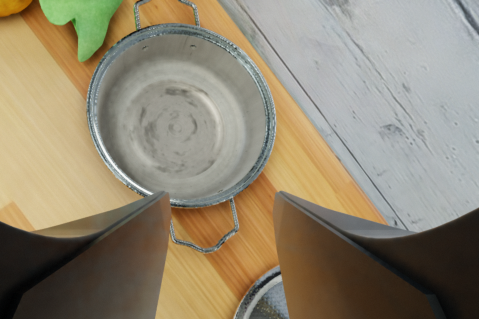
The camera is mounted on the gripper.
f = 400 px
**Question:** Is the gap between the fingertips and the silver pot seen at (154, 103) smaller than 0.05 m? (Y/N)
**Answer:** N

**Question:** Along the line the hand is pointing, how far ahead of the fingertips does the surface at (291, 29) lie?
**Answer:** 0.132 m

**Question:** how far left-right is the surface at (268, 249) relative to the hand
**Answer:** Right by 0.028 m

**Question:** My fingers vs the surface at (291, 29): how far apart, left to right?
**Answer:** Right by 0.040 m

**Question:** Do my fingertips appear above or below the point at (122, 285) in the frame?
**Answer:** Above

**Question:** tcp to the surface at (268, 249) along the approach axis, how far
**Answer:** 0.047 m

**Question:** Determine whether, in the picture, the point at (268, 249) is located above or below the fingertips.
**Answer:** Below

